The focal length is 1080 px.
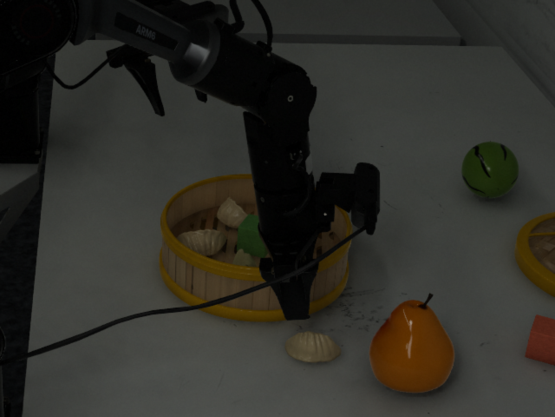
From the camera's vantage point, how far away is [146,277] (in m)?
1.22

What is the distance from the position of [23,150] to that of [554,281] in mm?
718

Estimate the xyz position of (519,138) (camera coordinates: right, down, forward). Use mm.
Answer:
(364, -105, 1619)

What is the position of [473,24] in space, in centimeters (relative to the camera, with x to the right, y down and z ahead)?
(39.1, -36.7, 215.7)

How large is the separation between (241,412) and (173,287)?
0.684ft

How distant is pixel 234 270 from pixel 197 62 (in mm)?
305

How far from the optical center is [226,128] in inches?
62.15

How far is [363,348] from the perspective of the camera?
1131 millimetres

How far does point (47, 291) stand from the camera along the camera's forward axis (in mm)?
1182

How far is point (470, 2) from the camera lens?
85.50 inches

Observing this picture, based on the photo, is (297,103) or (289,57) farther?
(289,57)

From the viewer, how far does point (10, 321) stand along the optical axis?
94.07 inches

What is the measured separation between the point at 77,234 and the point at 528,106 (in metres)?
0.80

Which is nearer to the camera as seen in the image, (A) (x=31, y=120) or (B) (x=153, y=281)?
(B) (x=153, y=281)

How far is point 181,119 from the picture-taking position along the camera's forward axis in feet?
5.23

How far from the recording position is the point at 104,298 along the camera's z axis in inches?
46.36

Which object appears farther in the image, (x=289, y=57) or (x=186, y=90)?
(x=289, y=57)
